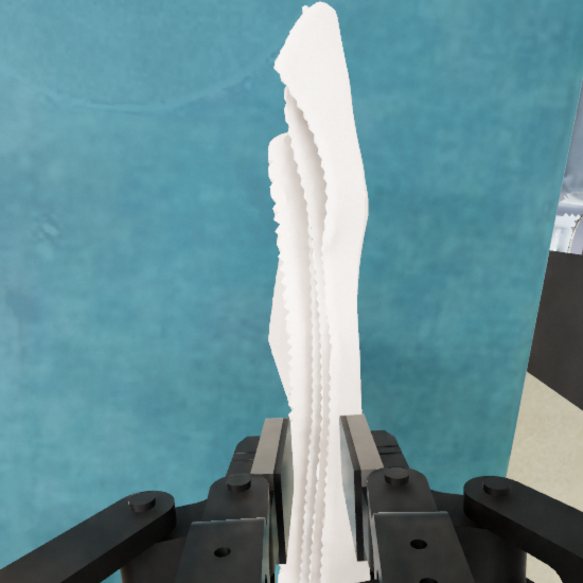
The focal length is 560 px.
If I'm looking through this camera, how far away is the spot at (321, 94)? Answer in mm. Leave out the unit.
174
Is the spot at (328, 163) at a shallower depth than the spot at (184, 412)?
Yes
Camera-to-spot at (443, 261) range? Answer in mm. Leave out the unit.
411
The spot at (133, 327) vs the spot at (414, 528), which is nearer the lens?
spot at (414, 528)
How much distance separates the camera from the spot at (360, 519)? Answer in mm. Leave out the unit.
119
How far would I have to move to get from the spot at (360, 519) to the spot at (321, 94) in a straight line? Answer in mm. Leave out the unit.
123
